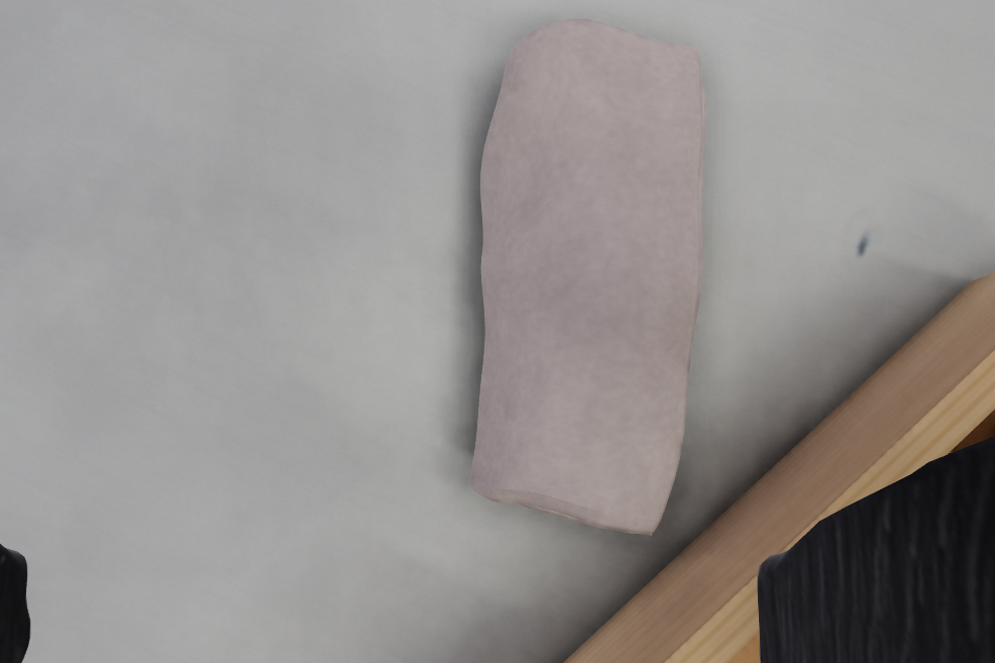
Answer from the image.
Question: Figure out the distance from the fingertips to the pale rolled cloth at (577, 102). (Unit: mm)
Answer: Approx. 121 mm

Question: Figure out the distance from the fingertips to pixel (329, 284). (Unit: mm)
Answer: Approx. 133 mm

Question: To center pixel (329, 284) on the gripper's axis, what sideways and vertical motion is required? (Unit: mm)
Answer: Left: 22 mm, down: 15 mm

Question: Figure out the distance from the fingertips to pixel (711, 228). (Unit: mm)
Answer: Approx. 148 mm

